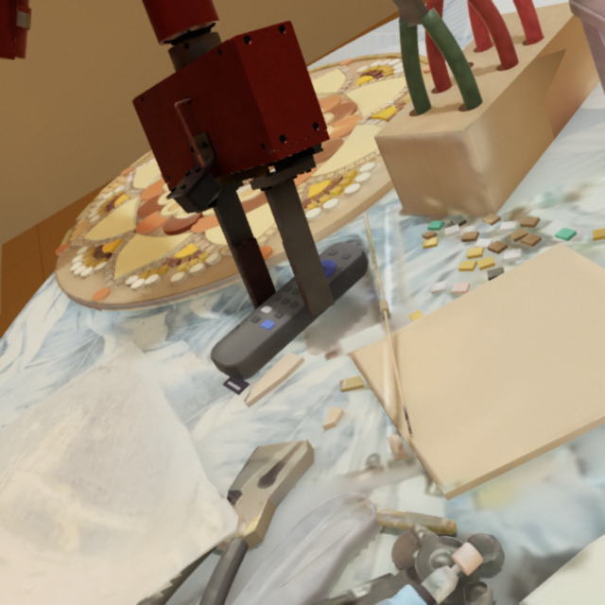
For pixel (45, 468) and the flat beige board at pixel (459, 378), which is farther from the camera?
Answer:
In this photo, of pixel (45, 468) and the flat beige board at pixel (459, 378), the more distant one is pixel (45, 468).
Estimate the camera's range to the black remote control at pixel (255, 352).
Answer:
The camera is separated from the black remote control at pixel (255, 352) by 488 millimeters.
Which is nearest the camera out of the pliers at pixel (525, 8) and pixel (280, 112)?
Answer:
Of pixel (280, 112) and the pliers at pixel (525, 8), the one nearer the lens is pixel (280, 112).
Depth to pixel (339, 511), please.
Answer:
The camera depth at pixel (339, 511) is 357 millimeters.
Give an estimate of the distance between the pliers at pixel (525, 8) and the flat beige board at pixel (459, 378).
Answer:
Taking depth into account, the pliers at pixel (525, 8) and the flat beige board at pixel (459, 378) are 322 millimeters apart.
If I'm looking through this camera, how far away is pixel (309, 566)?
Answer:
The camera sees pixel (309, 566) at a depth of 339 millimeters.
how far away is pixel (34, 557) from the camera in this shot
Answer:
The z-distance from the camera to pixel (34, 557) is 447 millimeters.
